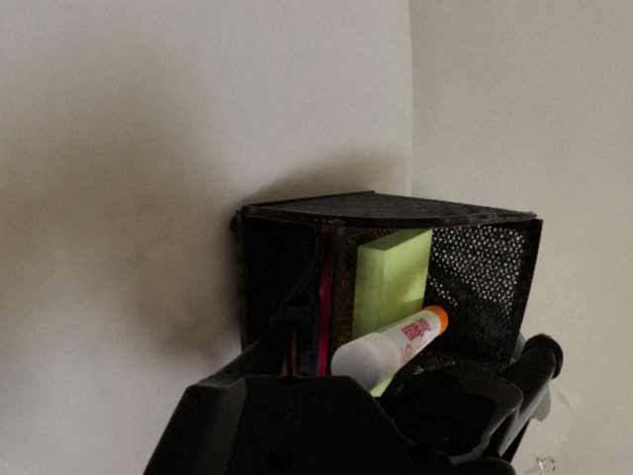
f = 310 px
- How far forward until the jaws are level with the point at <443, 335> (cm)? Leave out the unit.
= 3.9
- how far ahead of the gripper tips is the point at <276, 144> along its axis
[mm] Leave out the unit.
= 31
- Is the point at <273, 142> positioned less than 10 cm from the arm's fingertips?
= yes
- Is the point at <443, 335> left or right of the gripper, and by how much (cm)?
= 7.0 right
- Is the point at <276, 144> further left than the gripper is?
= yes
